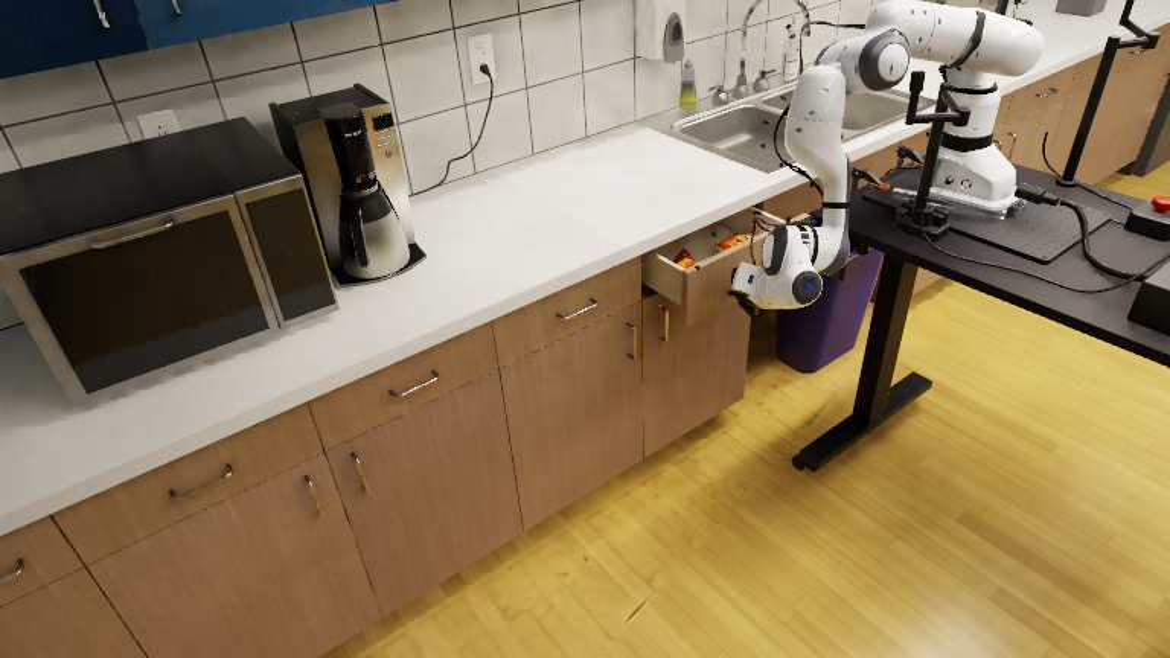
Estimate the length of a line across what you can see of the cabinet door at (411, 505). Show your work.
Actual size ≈ 41.9 cm
Edge pixels: (351, 534), (511, 459)
Size in the image = √((511 - 351)² + (534 - 459)²) = 177 px
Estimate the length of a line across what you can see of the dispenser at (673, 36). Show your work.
Actual size ≈ 14.6 cm
Edge pixels: (673, 12), (673, 63)
Size in the image = 63 - 12 = 51 px
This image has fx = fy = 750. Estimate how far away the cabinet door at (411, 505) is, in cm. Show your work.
Distance = focal length × actual size / size in the image = 750 × 41.9 / 177 = 177.5 cm
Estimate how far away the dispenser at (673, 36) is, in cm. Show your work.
Distance = focal length × actual size / size in the image = 750 × 14.6 / 51 = 214.7 cm
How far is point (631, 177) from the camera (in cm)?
210.7
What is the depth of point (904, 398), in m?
2.43
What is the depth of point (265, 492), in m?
1.51
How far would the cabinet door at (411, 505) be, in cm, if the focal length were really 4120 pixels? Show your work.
Distance = focal length × actual size / size in the image = 4120 × 41.9 / 177 = 975.3 cm
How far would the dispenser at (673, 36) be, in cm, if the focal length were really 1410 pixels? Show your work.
Distance = focal length × actual size / size in the image = 1410 × 14.6 / 51 = 403.6 cm
